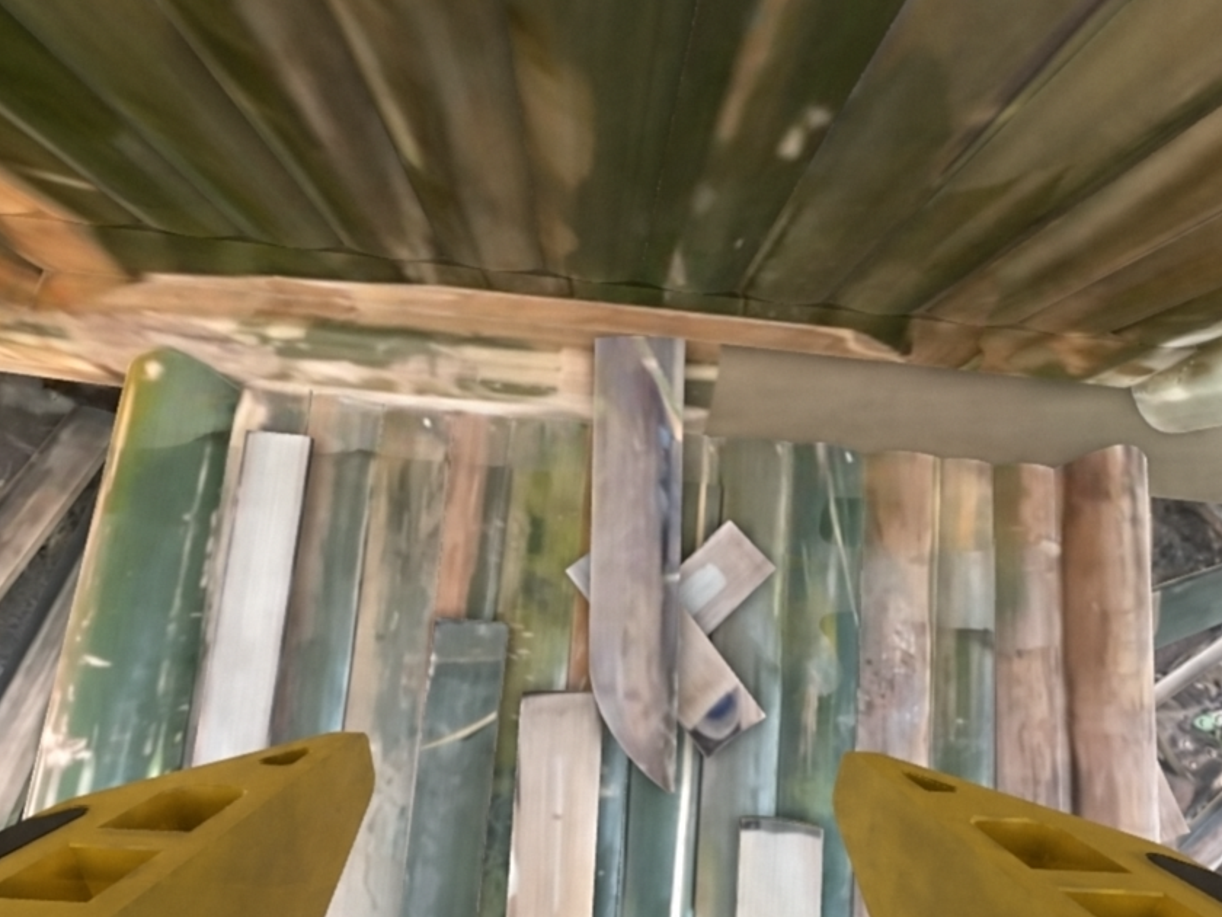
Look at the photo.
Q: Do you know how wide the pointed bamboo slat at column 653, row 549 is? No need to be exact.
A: The estimated width of the pointed bamboo slat at column 653, row 549 is 6 cm.
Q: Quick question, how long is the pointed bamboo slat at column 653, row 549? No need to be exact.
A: Lengthwise, the pointed bamboo slat at column 653, row 549 comes in at around 26 cm.
